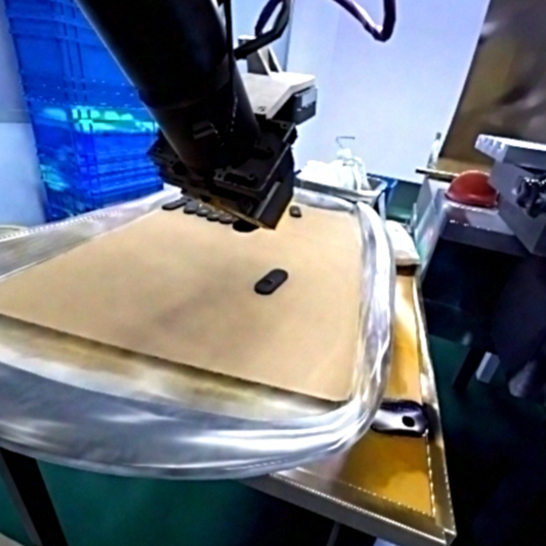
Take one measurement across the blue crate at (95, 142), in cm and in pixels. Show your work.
Physical size ≈ 28.3 cm
Opposite edges: (85, 177), (92, 106)
Apparent size = √((92 − 85)² + (177 − 106)²) = 71 px
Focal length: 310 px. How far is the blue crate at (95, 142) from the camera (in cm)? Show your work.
Depth = focal length × physical size / apparent size = 310 × 28.3 / 71 = 123.6 cm
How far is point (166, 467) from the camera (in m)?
0.139
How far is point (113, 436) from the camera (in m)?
0.144
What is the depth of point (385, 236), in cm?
42.5
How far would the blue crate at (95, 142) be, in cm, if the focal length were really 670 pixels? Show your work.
Depth = focal length × physical size / apparent size = 670 × 28.3 / 71 = 267.1 cm
